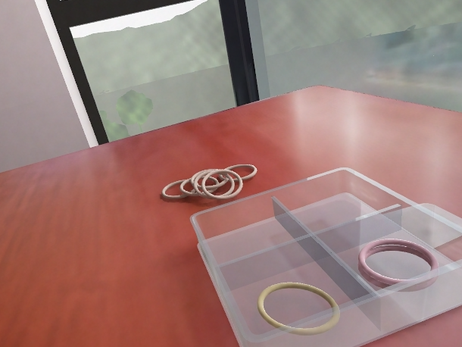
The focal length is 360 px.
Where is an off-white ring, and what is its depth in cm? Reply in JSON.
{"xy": [204, 179], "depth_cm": 17.7}
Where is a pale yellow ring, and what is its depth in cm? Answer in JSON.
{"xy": [316, 291], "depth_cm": 10.2}
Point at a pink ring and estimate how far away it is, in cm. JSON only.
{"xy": [373, 252], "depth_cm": 11.2}
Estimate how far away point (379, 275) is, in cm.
9.9
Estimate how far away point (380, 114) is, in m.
0.235
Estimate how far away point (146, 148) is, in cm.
27.7
